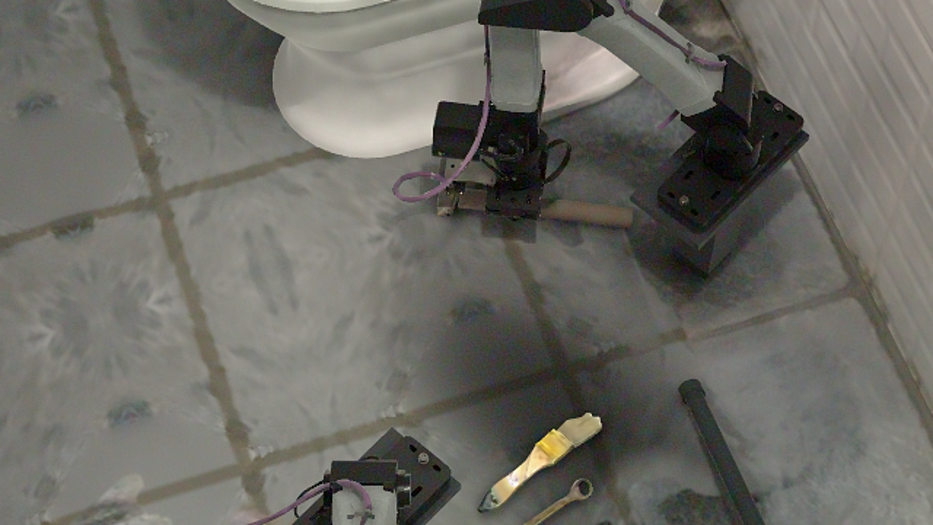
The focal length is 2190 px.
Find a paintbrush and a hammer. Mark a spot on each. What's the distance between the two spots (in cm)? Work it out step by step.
Paintbrush: pixel (580, 428), depth ~ 263.3 cm
Hammer: pixel (547, 210), depth ~ 278.1 cm
Offset across the image ~ 26.7 cm
Depth offset = 278.1 - 263.3 = 14.8 cm
Total distance = sqrt(offset across the image**2 + depth offset**2) = sqrt(26.7**2 + 14.8**2) = 30.5 cm
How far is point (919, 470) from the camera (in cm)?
262.3
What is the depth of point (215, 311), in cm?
272.7
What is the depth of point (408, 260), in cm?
276.7
